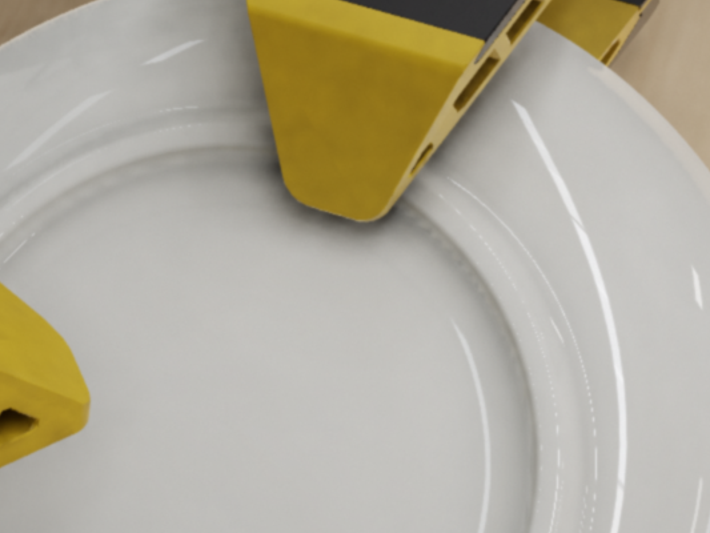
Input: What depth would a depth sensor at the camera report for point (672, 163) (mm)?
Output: approximately 388 millimetres
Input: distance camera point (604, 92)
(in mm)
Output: approximately 392 millimetres
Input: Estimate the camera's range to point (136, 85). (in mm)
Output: approximately 390 millimetres
